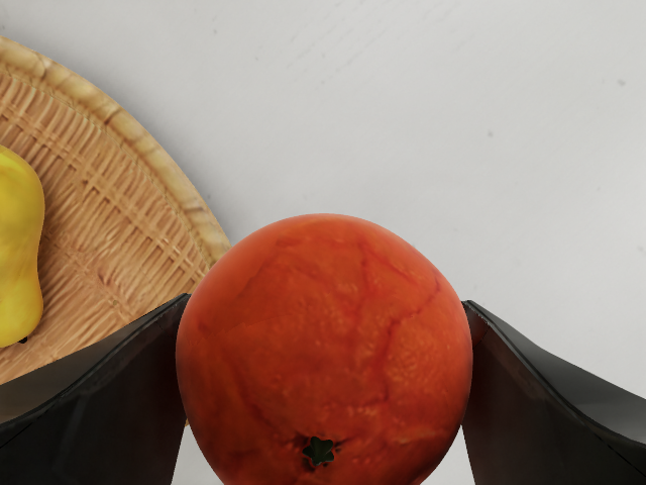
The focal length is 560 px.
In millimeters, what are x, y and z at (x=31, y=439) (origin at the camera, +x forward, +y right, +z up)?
(74, -39, -26)

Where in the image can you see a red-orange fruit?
(292, 385)

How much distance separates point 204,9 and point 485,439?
8.09 inches

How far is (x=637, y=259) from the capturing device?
25.1 cm

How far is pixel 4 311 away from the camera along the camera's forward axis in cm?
23.0

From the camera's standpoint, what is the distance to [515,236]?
25.3 cm

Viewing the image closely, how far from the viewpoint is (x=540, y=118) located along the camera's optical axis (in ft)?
0.788

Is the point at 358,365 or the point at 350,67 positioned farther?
the point at 350,67

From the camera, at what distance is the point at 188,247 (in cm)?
24.1

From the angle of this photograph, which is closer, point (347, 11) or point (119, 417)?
point (119, 417)

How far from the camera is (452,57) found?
23.7 cm

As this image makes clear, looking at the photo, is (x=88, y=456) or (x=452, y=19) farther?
(x=452, y=19)

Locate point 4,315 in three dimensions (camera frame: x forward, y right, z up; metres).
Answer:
(0.230, -0.132, -0.030)

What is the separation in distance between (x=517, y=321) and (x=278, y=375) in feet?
0.631

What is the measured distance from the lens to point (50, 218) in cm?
25.8

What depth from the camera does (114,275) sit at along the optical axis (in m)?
0.255

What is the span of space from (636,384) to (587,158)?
11.2 cm

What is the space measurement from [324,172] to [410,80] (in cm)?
5.4
